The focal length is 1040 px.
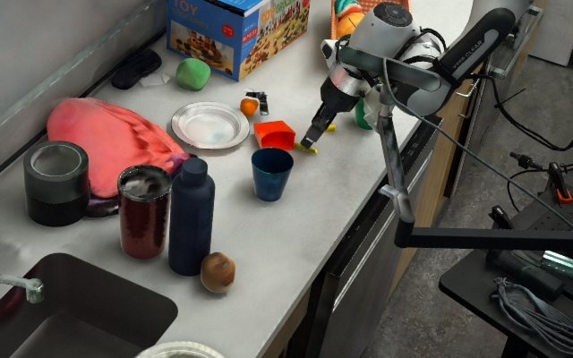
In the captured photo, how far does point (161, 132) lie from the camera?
206.8cm

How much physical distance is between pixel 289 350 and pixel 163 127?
2.704 feet

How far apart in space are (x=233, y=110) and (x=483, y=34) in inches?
23.24

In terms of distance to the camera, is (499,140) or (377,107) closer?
(377,107)

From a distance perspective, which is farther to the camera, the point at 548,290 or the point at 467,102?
the point at 467,102

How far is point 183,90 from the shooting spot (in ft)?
7.218

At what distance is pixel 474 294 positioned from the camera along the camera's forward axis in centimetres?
201.1

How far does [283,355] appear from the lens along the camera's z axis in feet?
6.743

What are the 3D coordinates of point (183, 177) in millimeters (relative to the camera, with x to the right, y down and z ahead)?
(-166, -2, 1669)

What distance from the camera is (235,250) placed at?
6.051 feet

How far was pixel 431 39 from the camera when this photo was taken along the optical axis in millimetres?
1894

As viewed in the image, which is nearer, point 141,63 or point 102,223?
point 102,223

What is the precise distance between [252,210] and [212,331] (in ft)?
1.017

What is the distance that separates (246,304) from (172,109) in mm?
560

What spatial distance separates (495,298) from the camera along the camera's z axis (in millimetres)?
2008

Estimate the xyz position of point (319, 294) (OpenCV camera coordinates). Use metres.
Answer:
(0.062, 0.218, 1.964)

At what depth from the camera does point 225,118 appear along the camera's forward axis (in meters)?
2.133
